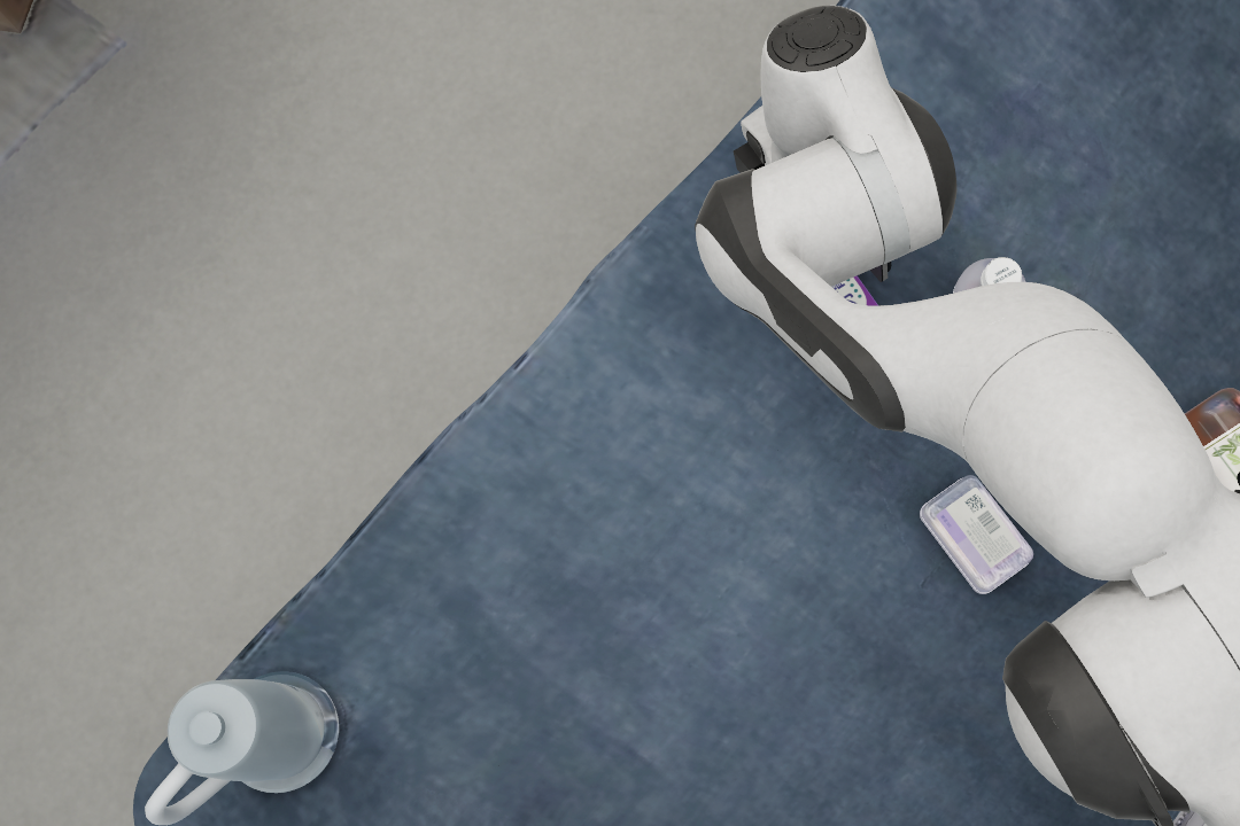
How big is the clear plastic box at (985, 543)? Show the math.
Physical size ≈ 9.4 cm
Opposite edges: (945, 490), (1010, 576)
Size in the image = √((1010 − 945)² + (576 − 490)²) = 108 px
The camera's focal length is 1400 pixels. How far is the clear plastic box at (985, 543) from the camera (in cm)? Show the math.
Distance = focal length × physical size / size in the image = 1400 × 9.4 / 108 = 121.9 cm
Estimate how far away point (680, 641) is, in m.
1.247
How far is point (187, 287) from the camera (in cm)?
211.7
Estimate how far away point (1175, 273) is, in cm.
132.1
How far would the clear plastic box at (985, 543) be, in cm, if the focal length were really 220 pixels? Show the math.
Distance = focal length × physical size / size in the image = 220 × 9.4 / 108 = 19.1 cm
